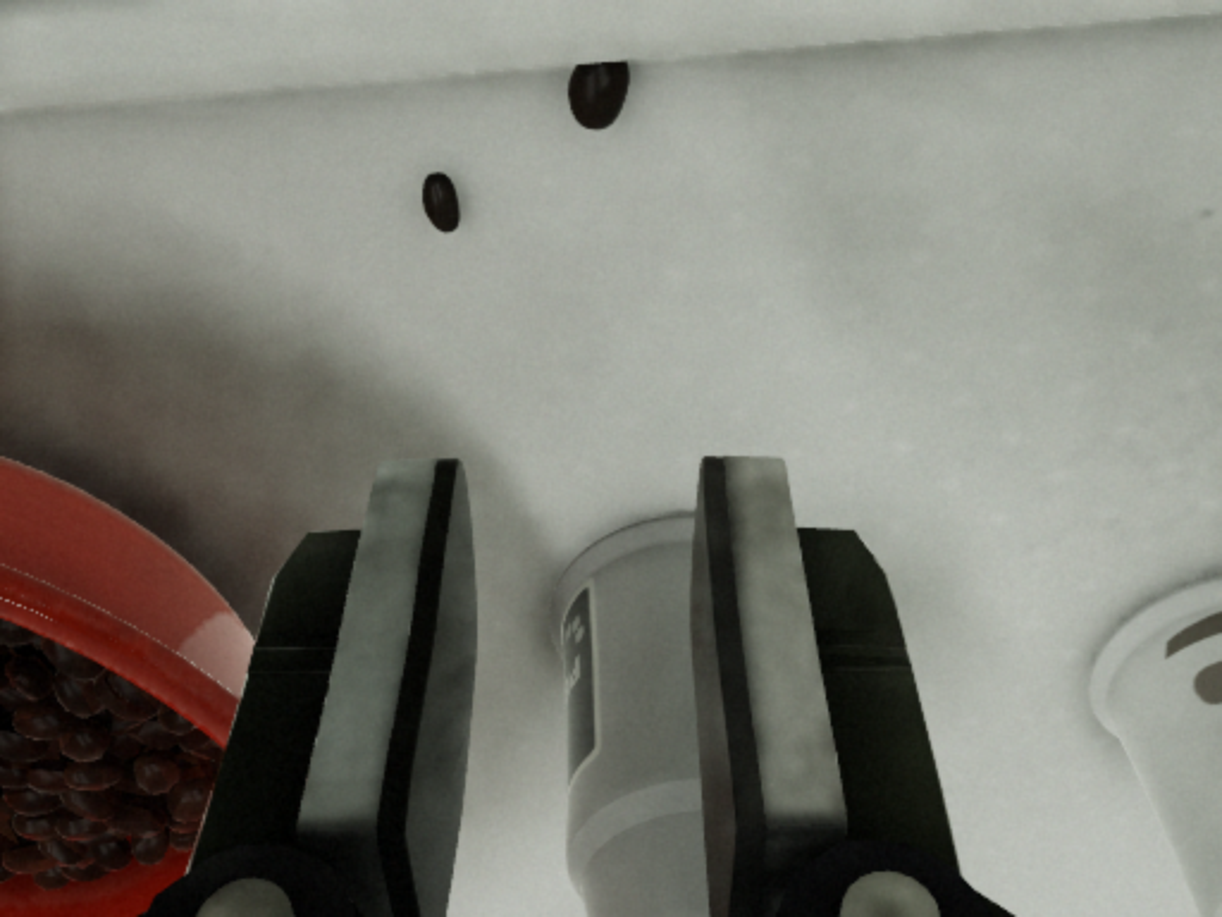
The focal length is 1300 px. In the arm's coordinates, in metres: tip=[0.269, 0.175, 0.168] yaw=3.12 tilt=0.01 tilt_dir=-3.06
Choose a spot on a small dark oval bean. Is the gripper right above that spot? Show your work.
Small dark oval bean: pixel (445, 218)
Going straight down, the gripper lands at: (585, 162)
Offset right in the image ≈ -0.018 m
Offset up in the image ≈ -0.006 m
Image right, in the arm's axes = (cos(yaw), sin(yaw)) = (cos(3.12), sin(3.12)) = (-1.000, 0.022)
Image up, in the arm's axes = (-sin(yaw), cos(yaw)) = (-0.022, -1.000)
Move = offset right × image right + offset up × image up = -0.018 × (-1.000, 0.022) + (-0.006) × (-0.022, -1.000) = (0.018, 0.006) m
Target = tip + move = (0.269, 0.175) + (0.018, 0.006) = (0.287, 0.181) m
Distance to move = √(0.018² + 0.006²) = 0.019 m
Lined up (within 0.02 m)? 0.019 < 0.02, so yes
